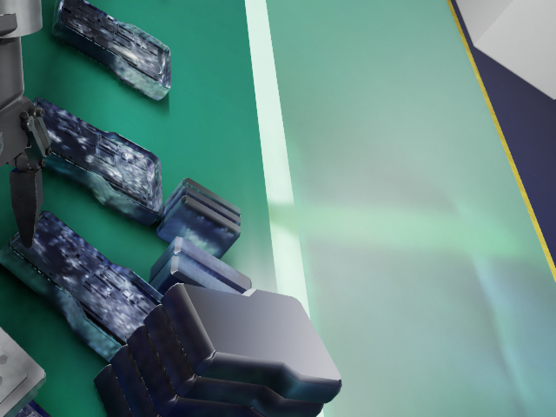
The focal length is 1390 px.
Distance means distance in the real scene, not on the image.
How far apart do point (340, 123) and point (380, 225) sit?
8.40 inches

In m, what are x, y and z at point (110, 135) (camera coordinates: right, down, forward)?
(-0.166, -0.072, 1.379)

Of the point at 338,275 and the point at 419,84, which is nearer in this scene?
the point at 338,275

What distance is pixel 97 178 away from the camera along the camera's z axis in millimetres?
1300

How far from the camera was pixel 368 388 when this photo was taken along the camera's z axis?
1.37m

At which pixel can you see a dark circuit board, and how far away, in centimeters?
(133,196), 132.0 centimeters

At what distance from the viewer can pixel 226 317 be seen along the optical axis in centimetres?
106.0

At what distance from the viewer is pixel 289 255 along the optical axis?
1.48 m

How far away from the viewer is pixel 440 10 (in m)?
2.57

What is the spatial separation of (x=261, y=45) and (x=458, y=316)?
1.587 ft

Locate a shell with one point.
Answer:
(265, 321)

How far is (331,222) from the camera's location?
1.60 metres

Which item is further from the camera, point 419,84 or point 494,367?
point 419,84

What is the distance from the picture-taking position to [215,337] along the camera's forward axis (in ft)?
3.38

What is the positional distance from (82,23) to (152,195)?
272mm

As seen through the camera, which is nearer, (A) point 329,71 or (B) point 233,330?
(B) point 233,330

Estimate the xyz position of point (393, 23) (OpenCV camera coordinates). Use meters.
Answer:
(0.195, -0.311, 2.329)

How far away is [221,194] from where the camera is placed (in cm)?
148.3

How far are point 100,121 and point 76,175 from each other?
149 millimetres
